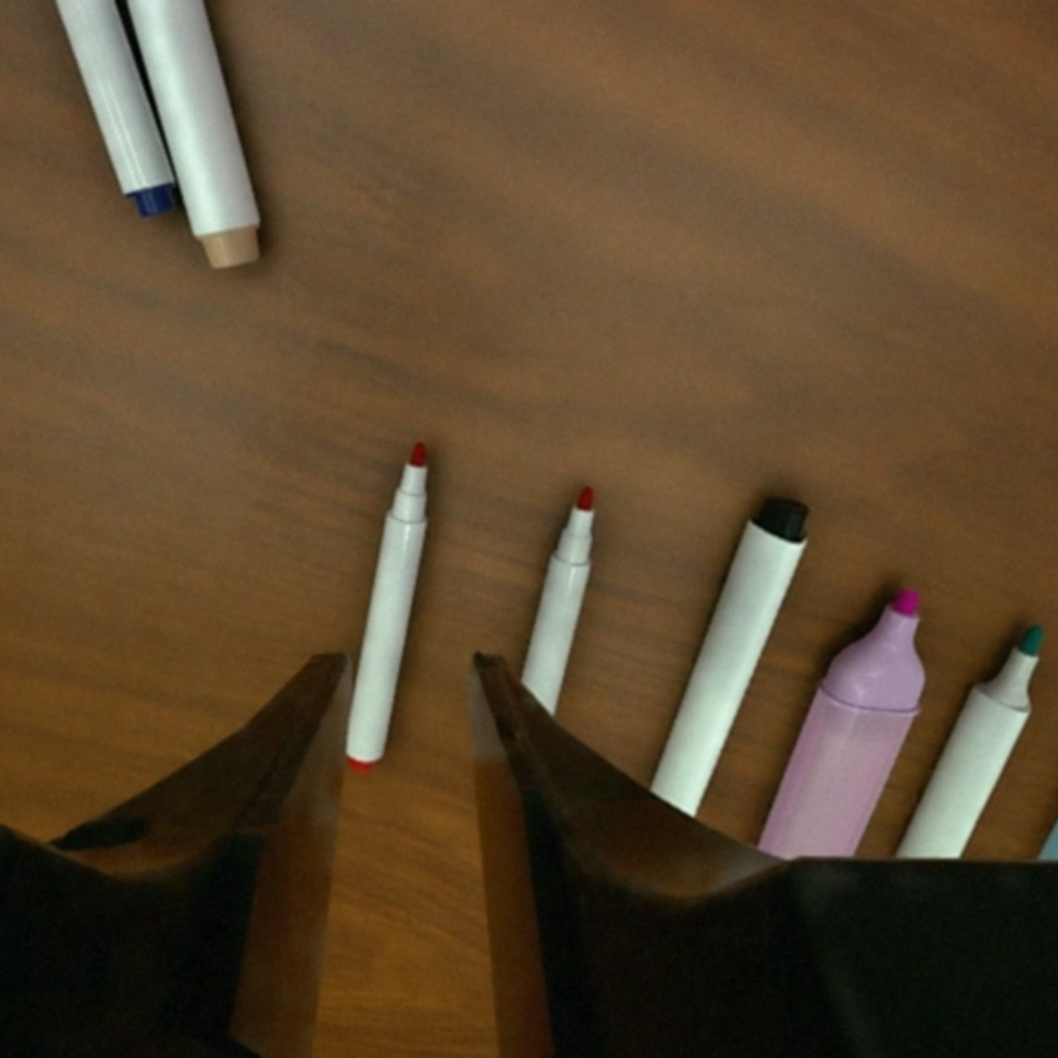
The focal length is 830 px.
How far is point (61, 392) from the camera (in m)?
0.183
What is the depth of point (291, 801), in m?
0.086
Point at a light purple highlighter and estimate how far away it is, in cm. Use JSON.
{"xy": [856, 774], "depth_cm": 20.7}
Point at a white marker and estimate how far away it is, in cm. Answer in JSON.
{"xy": [197, 70], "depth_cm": 14.9}
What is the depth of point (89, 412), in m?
0.185
